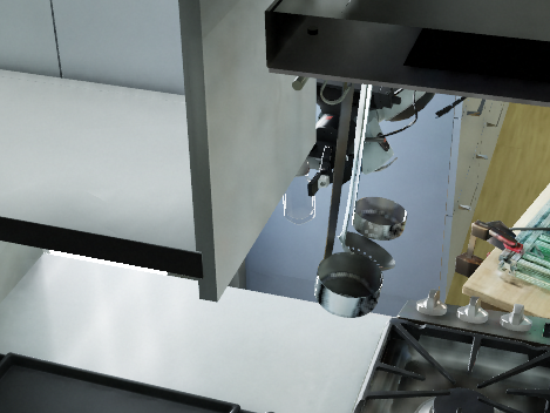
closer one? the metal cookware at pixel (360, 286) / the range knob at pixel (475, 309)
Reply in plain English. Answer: The metal cookware is nearer the lens.
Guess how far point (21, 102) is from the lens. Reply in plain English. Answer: Around 1.3 m.
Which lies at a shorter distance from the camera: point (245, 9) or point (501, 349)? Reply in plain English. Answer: Point (245, 9), by the look of it.
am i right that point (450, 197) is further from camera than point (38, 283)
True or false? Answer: True
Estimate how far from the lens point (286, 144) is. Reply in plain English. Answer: Point (286, 144) sits about 1.2 m away.
